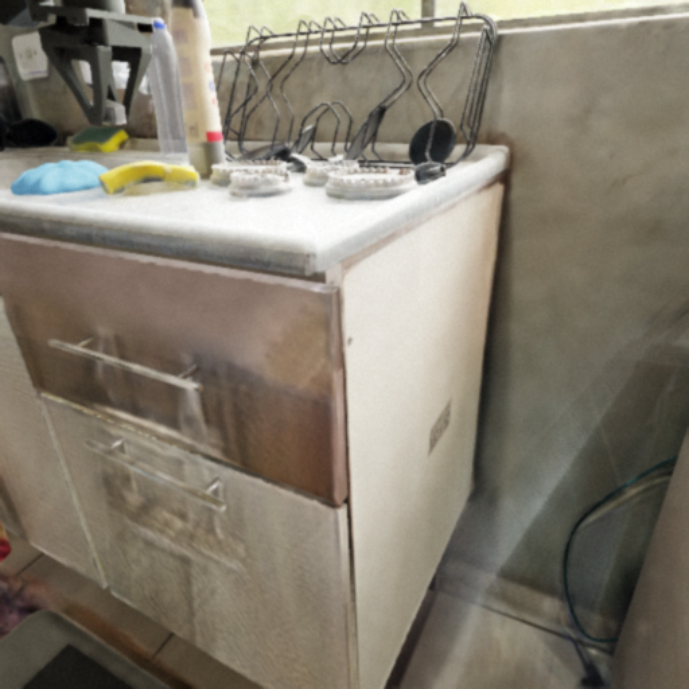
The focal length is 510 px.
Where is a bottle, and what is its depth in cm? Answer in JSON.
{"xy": [187, 47], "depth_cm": 59.2}
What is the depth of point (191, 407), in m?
0.508
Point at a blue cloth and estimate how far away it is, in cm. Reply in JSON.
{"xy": [43, 182], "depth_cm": 57.3}
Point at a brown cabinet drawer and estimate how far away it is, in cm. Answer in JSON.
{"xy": [144, 358], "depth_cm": 51.4}
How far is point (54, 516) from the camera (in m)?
0.818
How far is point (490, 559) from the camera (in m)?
1.078
